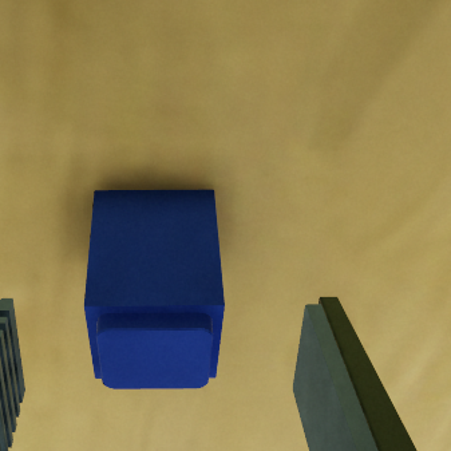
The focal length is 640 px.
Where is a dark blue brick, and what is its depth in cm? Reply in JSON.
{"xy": [171, 301], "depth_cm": 14.6}
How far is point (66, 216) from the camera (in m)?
0.179
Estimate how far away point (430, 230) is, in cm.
18.3
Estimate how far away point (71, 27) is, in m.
0.136
